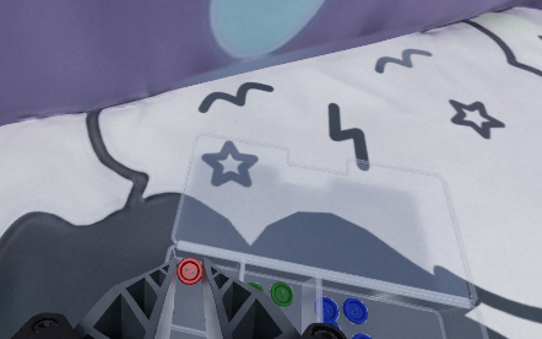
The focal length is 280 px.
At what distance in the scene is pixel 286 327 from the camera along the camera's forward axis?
0.066 m

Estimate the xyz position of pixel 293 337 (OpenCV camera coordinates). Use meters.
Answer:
(0.004, 0.041, 0.063)

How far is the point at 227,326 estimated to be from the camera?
0.206 feet

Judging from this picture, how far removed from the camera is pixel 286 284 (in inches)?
5.38

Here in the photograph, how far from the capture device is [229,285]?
83mm

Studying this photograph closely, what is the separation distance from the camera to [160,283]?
8.9 cm

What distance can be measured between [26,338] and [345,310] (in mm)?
131

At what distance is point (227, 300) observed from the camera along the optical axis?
0.264 feet

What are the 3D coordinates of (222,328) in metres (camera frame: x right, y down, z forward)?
(-0.012, 0.041, 0.061)

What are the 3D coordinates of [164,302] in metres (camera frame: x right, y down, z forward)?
(-0.029, 0.040, 0.067)

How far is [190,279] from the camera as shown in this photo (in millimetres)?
110

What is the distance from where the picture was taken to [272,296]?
0.431ft

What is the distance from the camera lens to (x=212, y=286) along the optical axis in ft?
0.260
